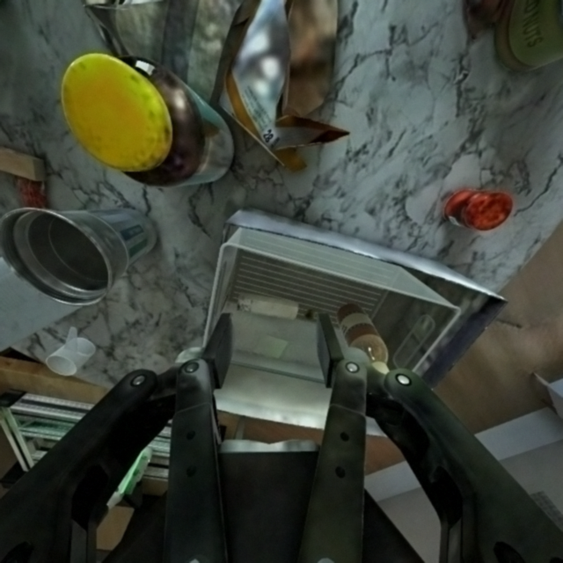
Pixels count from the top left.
[request] What is the direct line distance between the snack bag at [293, 34] and the grey tapered container at [75, 268] (centimeters)? Say it as you would aloud.
[reply] thirty-three centimetres
[request] Would the spot at [383, 398] be farther from the viewpoint than the grey tapered container at [75, 268]? Yes or no?
[reply] no
[request] Camera distance of the clear measuring cup at [62, 365] (centimeters)? Say it as you would aloud.
[reply] thirty-nine centimetres
[request] Looking at this photo, what's the depth of the snack bag at [293, 34] (centimeters)? Say it as you would aloud.
[reply] twenty centimetres
